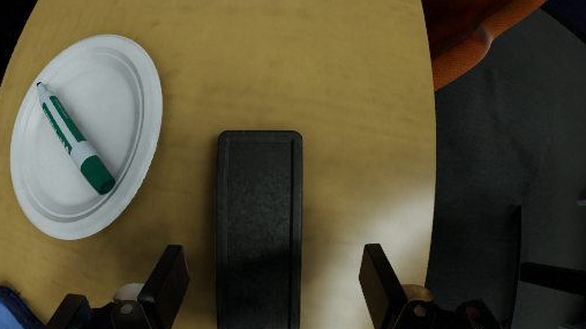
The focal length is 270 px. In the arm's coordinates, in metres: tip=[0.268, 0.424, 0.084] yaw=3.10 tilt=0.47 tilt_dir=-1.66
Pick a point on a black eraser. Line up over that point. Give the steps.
Black eraser: at (254, 193)
Going straight down, the gripper lands at: (274, 244)
Offset right in the picture ≈ -0.011 m
Offset up in the picture ≈ 0.030 m
Picture right, in the arm's axes = (cos(yaw), sin(yaw)) = (cos(3.10), sin(3.10)) = (-0.999, 0.042)
Picture up, in the arm's axes = (-sin(yaw), cos(yaw)) = (-0.042, -0.999)
Move = offset right × picture right + offset up × picture up = -0.011 × (-0.999, 0.042) + 0.030 × (-0.042, -0.999) = (0.010, -0.030) m
Target = tip + move = (0.268, 0.424) + (0.010, -0.030) = (0.278, 0.394) m
Length of the move = √(0.010² + (-0.030)²) = 0.032 m
Lined up to begin with (within 0.02 m)? 0.032 ≥ 0.02, so no
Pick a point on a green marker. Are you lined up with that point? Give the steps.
Green marker: at (70, 133)
Going straight down, the gripper lands at: (274, 244)
Offset right in the picture ≈ -0.149 m
Offset up in the picture ≈ 0.071 m
Picture right, in the arm's axes = (cos(yaw), sin(yaw)) = (cos(3.10), sin(3.10)) = (-0.999, 0.042)
Picture up, in the arm's axes = (-sin(yaw), cos(yaw)) = (-0.042, -0.999)
Move = offset right × picture right + offset up × picture up = -0.149 × (-0.999, 0.042) + 0.071 × (-0.042, -0.999) = (0.146, -0.077) m
Target = tip + move = (0.268, 0.424) + (0.146, -0.077) = (0.414, 0.347) m
Length of the move = √(0.146² + (-0.077)²) = 0.165 m
Lined up (within 0.02 m)? 0.165 ≥ 0.02, so no
